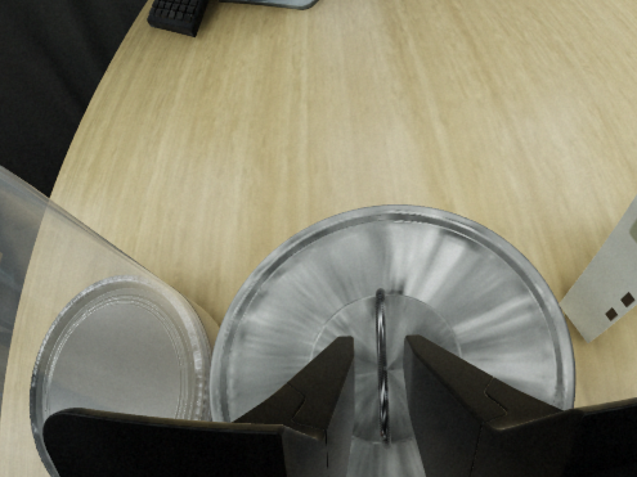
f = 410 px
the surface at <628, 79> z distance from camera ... 28.7 centimetres.
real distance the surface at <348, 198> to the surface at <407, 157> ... 5.5 centimetres.
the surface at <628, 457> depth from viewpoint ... 3.1 centimetres.
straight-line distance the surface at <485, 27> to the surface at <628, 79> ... 15.1 centimetres.
